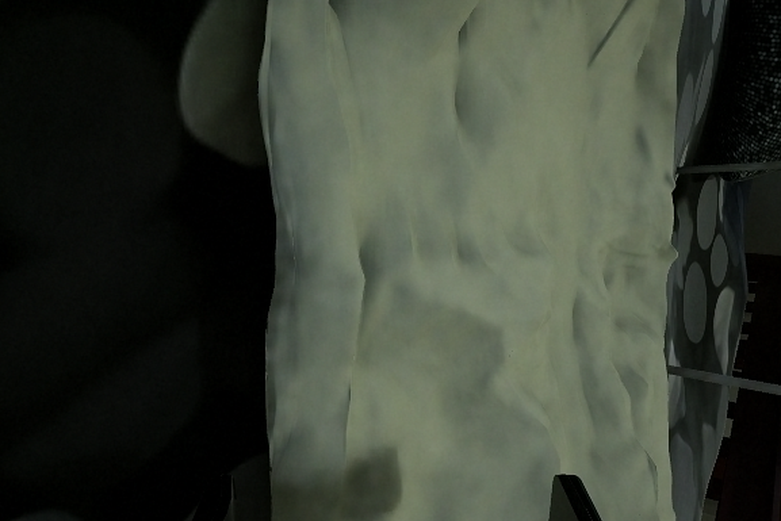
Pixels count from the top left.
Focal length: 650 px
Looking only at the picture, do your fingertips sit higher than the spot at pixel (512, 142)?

no

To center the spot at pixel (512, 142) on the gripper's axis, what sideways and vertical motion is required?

1 inch to the right / 4 inches up

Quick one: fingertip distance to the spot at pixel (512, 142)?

approximately 4 inches

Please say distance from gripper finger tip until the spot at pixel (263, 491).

approximately 2 inches

